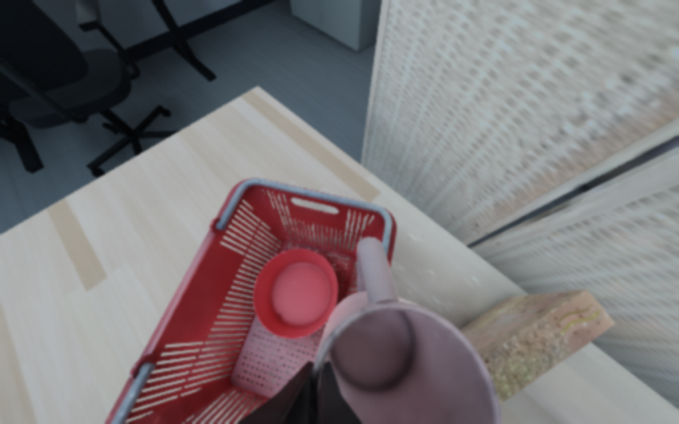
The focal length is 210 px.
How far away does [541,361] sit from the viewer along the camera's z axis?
20.2 centimetres

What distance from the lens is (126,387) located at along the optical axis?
182 millimetres

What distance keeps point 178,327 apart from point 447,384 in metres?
0.241

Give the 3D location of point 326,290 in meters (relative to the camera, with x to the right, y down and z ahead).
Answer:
(-0.020, 0.124, 0.336)

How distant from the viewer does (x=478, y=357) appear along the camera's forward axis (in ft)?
0.294

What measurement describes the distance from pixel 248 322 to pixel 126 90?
55.85 inches

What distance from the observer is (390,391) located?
0.527 feet

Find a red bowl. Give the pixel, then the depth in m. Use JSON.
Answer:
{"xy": [287, 304], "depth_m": 0.328}

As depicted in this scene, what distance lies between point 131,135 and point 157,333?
1728mm

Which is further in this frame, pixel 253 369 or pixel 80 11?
pixel 80 11

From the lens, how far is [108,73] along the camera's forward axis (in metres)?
1.067

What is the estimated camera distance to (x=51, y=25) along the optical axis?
2.473ft

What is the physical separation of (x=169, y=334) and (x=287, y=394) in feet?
0.700

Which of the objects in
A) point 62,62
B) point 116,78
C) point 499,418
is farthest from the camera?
point 116,78

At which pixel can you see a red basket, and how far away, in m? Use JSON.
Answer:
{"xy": [215, 266], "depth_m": 0.245}

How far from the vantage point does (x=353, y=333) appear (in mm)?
178

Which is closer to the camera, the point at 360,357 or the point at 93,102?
the point at 360,357

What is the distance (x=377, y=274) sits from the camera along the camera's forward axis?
0.349 feet

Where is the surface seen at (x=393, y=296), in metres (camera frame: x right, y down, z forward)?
(0.025, 0.039, 0.099)
